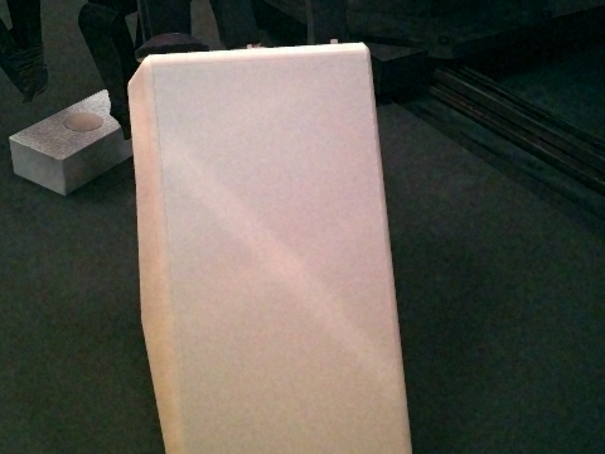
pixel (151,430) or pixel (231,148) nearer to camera pixel (231,148)
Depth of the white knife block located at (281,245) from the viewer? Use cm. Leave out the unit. 27.1
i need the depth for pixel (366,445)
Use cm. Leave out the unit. 27.9
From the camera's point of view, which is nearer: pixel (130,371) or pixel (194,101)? pixel (194,101)
